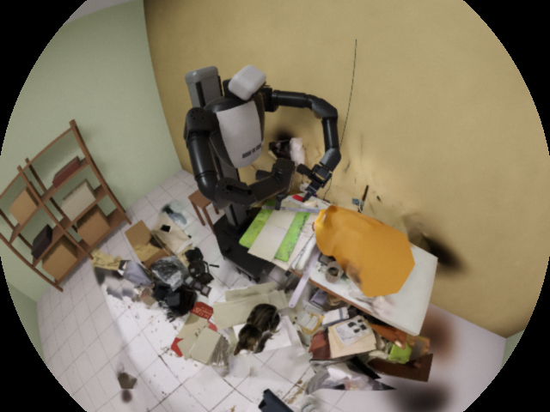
### Kindly provide the distance between the green cutting board at pixel <301, 220> and the orange-yellow bag at pixel <373, 242>.
A: 405.9 cm
B: 42.7 cm
C: 90.5 cm
D: 191.6 cm
B

### Could you estimate how far the green cutting board at pixel <301, 220> is from the camera?
A: 50.9 cm
B: 205.3 cm
C: 412.4 cm
D: 102.2 cm
D

### Can you tell how far the spot at pixel <280, 229> is from the camera?
A: 98.1 cm
B: 186.8 cm
A

### Which is nearest the camera out of the tabby cat at pixel <249, 336> and the spot at pixel <139, 243>?
A: the spot at pixel <139, 243>
B: the tabby cat at pixel <249, 336>
B

### Okay, the spot at pixel <272, 399> versus the orange-yellow bag at pixel <373, 242>: which one's closer to the camera?
A: the orange-yellow bag at pixel <373, 242>
B: the spot at pixel <272, 399>
A

### Which would the camera see as farther away: the spot at pixel <282, 335> or the spot at pixel <189, 294>?
A: the spot at pixel <282, 335>
B: the spot at pixel <189, 294>
B

